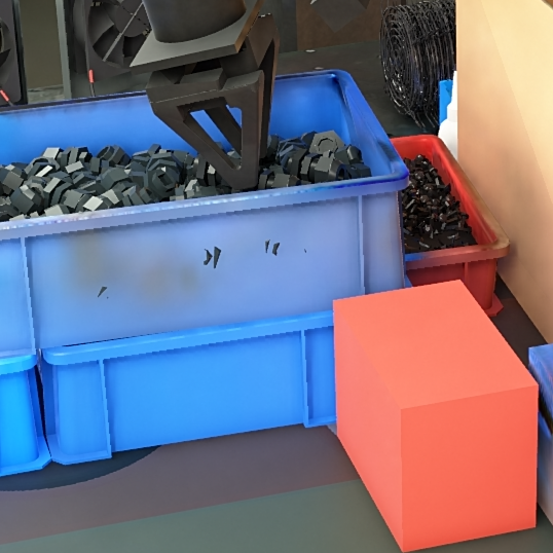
Q: For the log: distance between the black wire cylinder at (412,80) and the red box at (477,429)?
A: 0.57 meters
Q: Could you estimate how much farther the black wire cylinder at (412,80) is from the camera than pixel (346,537)?
A: 0.47 meters
Q: For the log: distance between pixel (328,382) and pixel (418,120)?
A: 0.45 meters
